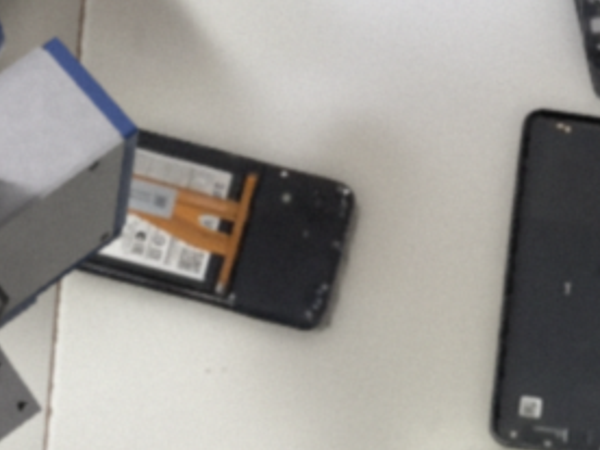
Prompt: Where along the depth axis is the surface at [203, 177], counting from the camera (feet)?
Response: The estimated depth of the surface at [203, 177] from the camera is 6.0 ft.

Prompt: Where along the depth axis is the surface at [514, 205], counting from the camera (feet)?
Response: The estimated depth of the surface at [514, 205] from the camera is 6.0 ft.

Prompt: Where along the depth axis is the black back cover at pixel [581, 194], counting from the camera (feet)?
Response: The estimated depth of the black back cover at pixel [581, 194] from the camera is 6.0 ft.

